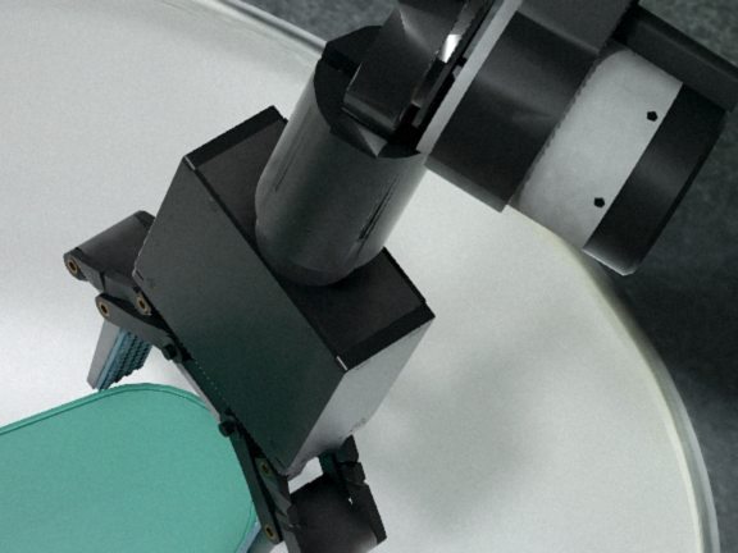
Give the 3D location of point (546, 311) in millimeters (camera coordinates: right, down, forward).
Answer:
(67, 13, 1452)

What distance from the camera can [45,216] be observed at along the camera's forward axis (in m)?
1.527

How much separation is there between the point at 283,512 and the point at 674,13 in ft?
0.756

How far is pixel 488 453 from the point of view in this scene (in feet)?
4.912

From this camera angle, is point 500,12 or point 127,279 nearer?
point 500,12

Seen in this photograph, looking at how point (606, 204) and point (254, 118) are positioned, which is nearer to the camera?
point (606, 204)

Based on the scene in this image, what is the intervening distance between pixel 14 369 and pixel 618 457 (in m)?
0.251

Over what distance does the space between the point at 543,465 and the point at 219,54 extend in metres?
0.203

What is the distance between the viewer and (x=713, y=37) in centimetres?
138.7

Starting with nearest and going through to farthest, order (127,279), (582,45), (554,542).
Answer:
(582,45) < (127,279) < (554,542)

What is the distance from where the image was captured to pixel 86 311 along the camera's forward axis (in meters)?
1.531

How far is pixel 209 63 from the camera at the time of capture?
4.801ft

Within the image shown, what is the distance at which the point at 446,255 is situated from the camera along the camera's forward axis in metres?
1.475

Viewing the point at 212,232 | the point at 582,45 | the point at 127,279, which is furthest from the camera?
the point at 127,279

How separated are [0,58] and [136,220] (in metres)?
0.115

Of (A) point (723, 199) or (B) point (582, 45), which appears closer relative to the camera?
(B) point (582, 45)

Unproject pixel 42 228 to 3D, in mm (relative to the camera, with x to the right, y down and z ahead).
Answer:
(-130, -19, 1528)

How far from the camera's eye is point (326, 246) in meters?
1.233

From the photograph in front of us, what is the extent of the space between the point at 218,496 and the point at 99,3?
0.192m

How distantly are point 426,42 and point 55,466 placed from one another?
0.377 meters

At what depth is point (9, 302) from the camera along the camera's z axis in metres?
1.532

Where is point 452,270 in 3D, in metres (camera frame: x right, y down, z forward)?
(0.032, -0.002, 1.478)

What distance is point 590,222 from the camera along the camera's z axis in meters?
1.133
